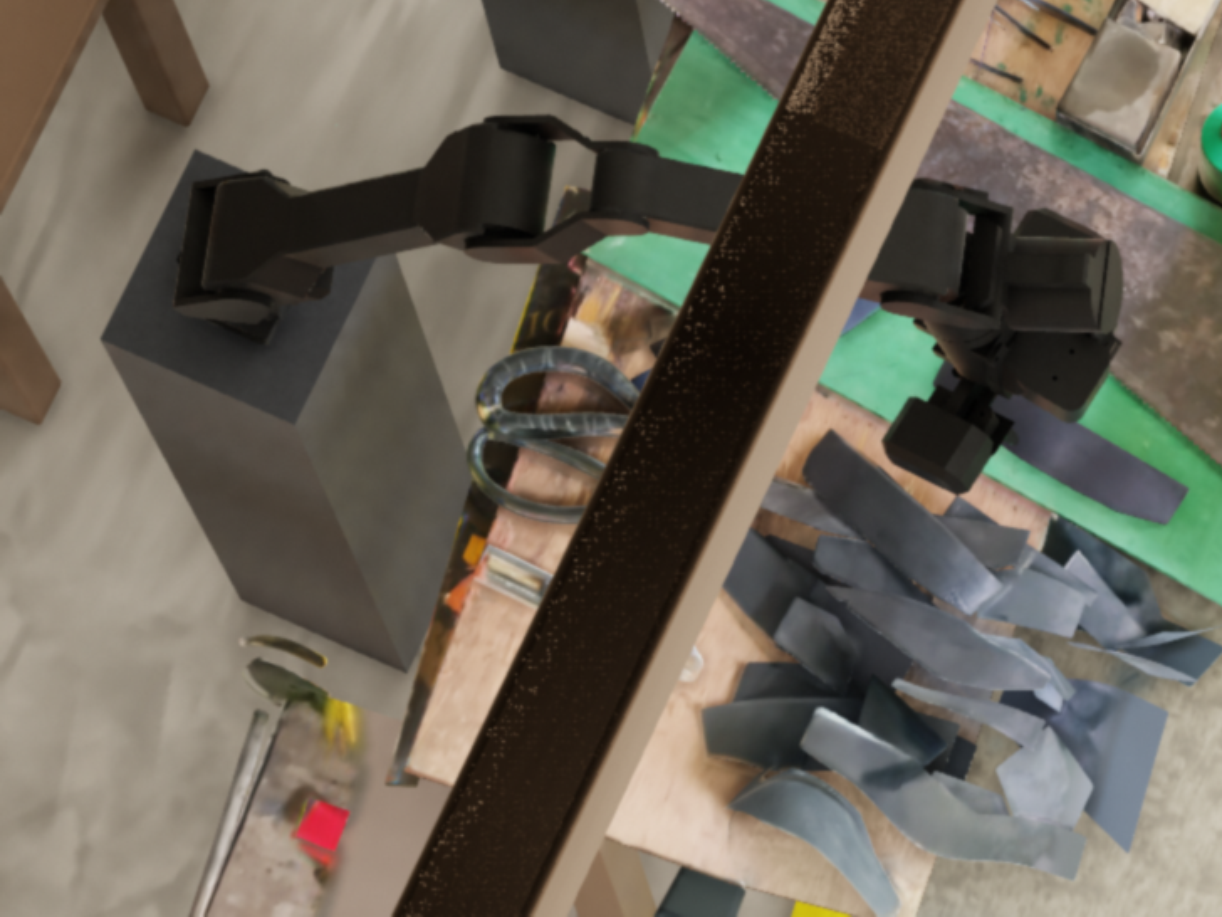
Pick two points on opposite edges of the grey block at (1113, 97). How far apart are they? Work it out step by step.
True size ≈ 7.0 cm
Endpoints: (1096, 132), (1144, 36)
Apparent size = √((1144 − 1096)² + (132 − 36)²) = 107 px
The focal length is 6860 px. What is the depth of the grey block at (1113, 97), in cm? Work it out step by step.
Depth = focal length × true size ÷ apparent size = 6860 × 7.0 ÷ 107 = 448.8 cm
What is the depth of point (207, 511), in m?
4.881
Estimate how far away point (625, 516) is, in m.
2.646
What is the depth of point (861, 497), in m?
4.348
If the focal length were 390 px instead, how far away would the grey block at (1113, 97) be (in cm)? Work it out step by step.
Depth = focal length × true size ÷ apparent size = 390 × 7.0 ÷ 107 = 25.5 cm
